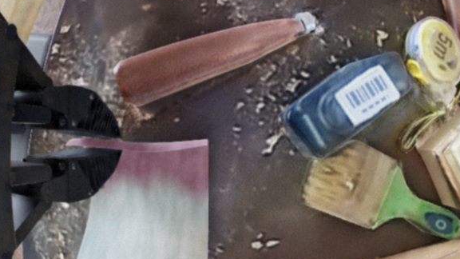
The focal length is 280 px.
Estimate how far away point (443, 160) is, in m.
0.171
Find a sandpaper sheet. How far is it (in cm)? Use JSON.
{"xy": [146, 238], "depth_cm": 18.4}
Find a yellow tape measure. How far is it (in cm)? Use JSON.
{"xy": [430, 41], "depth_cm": 16.9}
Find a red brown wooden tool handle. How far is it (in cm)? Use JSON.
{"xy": [145, 81], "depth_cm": 17.3}
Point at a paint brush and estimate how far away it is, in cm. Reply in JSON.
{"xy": [366, 180], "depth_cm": 19.1}
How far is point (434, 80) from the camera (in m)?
0.174
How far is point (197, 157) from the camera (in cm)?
19.4
